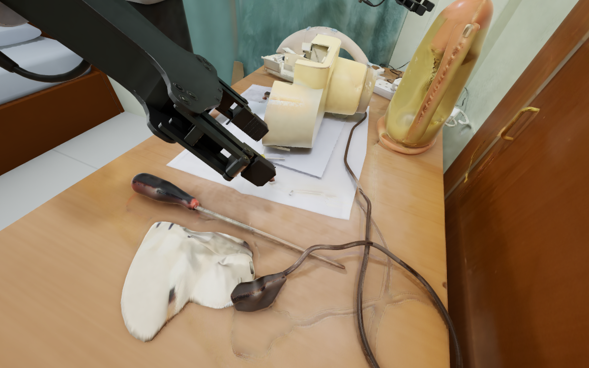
Straight-line distance, the long screwdriver located at (153,185) to the cream appliance housing located at (317,78): 0.314 metres.
Straight-line distance, the dark brown power cord located at (249,300) to the surface at (371,235): 0.208 metres.
Straight-line distance, the yellow container located at (439,70) to the surface at (441,351): 0.411 metres.
Straight-line distance, the surface at (441,58) to the surface at (279,178): 0.357 metres.
Straight-line distance, the surface at (212,218) to the surface at (160,365): 0.183 metres.
The depth of the surface at (371,235) is 0.359 metres.
In camera coordinates, the yellow container located at (439,70) has a depth of 0.396 metres.
